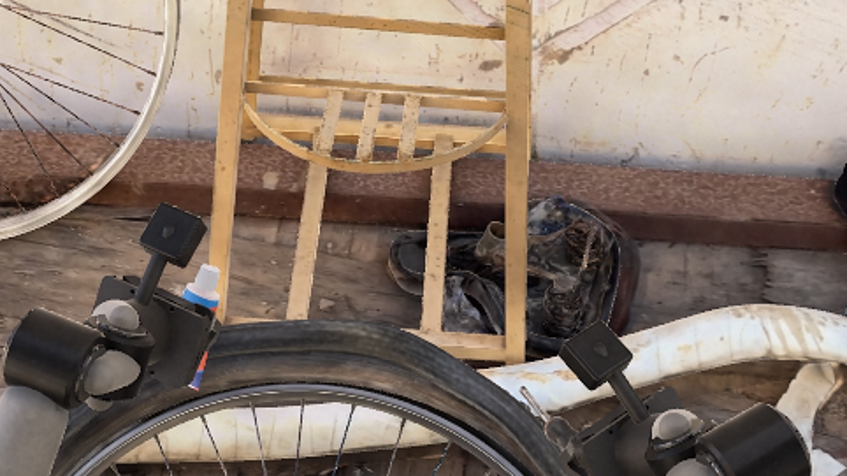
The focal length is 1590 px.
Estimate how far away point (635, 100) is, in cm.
190.6
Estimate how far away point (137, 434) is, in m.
1.478
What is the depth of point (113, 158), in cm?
180.7
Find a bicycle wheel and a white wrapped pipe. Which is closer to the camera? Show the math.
Bicycle wheel: at (329, 373), depth ≈ 147.8 cm
White wrapped pipe: at (823, 332), depth ≈ 162.8 cm
Depths: 147.8 < 162.8
Closer to the camera: bicycle wheel
